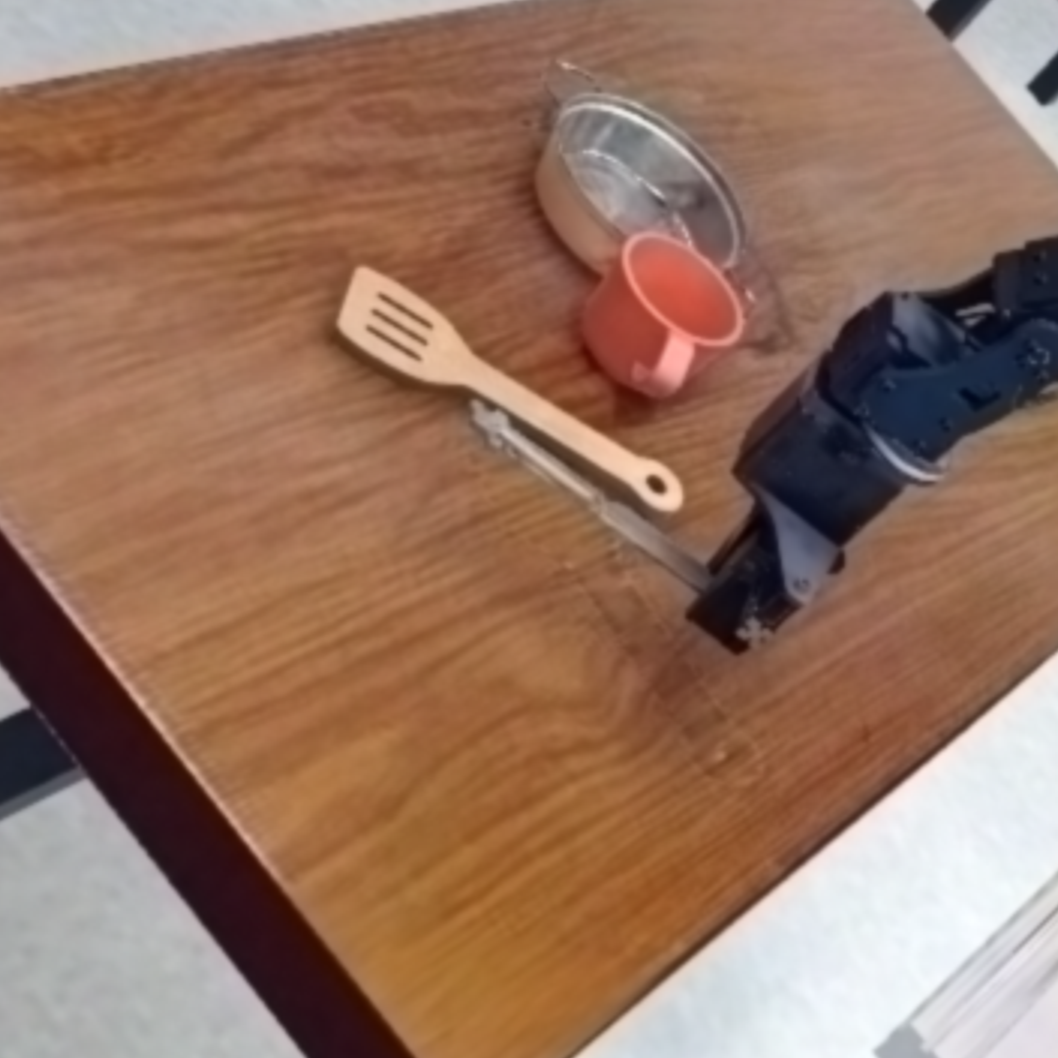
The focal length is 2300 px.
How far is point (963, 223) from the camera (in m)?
1.224
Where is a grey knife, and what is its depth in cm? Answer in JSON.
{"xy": [575, 488], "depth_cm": 78.8}
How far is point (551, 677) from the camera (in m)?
0.814
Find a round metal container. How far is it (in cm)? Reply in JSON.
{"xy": [608, 193], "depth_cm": 101.9}
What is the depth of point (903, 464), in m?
0.741
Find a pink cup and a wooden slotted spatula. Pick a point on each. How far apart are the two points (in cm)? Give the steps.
Pink cup: at (662, 296), depth ≈ 96.6 cm
Wooden slotted spatula: at (401, 320), depth ≈ 86.3 cm
Gap across the image ≈ 9.5 cm
Depth gap = 96.6 - 86.3 = 10.3 cm
Distance = sqrt(gap across the image^2 + depth gap^2) = sqrt(9.5^2 + 10.3^2) = 14.0 cm
